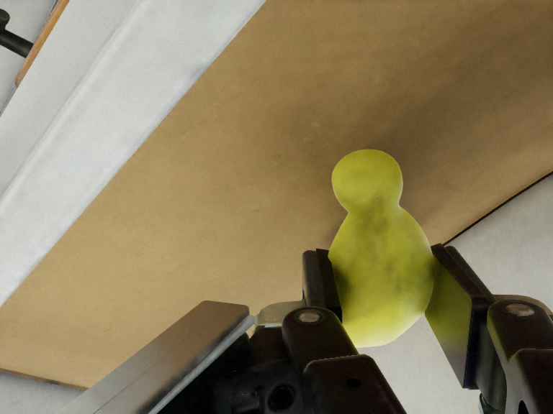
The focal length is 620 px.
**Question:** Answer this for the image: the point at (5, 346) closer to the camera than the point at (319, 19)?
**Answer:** nope

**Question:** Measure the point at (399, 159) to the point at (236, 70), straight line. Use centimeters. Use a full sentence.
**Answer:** The straight-line distance between the point at (399, 159) and the point at (236, 70) is 6.7 cm.

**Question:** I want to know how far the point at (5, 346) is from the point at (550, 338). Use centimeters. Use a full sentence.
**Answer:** Measured in 3D, the distance from the point at (5, 346) to the point at (550, 338) is 24.8 cm.

